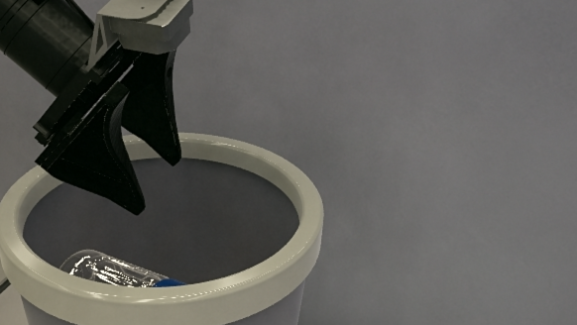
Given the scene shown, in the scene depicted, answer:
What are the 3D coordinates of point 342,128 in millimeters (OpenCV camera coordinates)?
(54, -34, 841)

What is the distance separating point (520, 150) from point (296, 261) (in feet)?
0.959

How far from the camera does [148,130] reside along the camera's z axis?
663 millimetres

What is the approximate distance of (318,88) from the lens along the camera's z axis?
831 mm

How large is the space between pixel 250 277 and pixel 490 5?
0.339 metres

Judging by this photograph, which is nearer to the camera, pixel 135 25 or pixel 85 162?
pixel 135 25

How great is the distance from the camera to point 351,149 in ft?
2.783

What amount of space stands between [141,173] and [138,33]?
0.276 metres

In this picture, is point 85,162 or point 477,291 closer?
point 85,162

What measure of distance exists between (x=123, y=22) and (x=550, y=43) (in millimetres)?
397

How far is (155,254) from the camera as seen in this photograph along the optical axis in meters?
0.818

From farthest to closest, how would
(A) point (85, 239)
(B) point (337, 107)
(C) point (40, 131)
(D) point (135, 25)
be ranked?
(B) point (337, 107) > (A) point (85, 239) > (C) point (40, 131) > (D) point (135, 25)

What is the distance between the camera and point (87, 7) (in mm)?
878

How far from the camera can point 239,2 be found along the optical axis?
0.818 m

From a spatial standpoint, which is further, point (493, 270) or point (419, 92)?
point (493, 270)

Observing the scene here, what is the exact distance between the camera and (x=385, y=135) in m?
0.829

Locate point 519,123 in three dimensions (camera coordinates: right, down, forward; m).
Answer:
(0.215, -0.037, 0.778)

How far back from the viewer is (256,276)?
1.914 feet

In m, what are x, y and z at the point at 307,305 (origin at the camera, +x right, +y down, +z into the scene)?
(0.022, 0.164, 0.956)

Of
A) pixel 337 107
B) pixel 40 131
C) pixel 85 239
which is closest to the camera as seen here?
pixel 40 131

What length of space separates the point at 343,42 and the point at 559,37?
7.78 inches

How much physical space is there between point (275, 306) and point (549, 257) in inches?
13.36

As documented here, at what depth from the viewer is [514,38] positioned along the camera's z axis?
2.445 feet
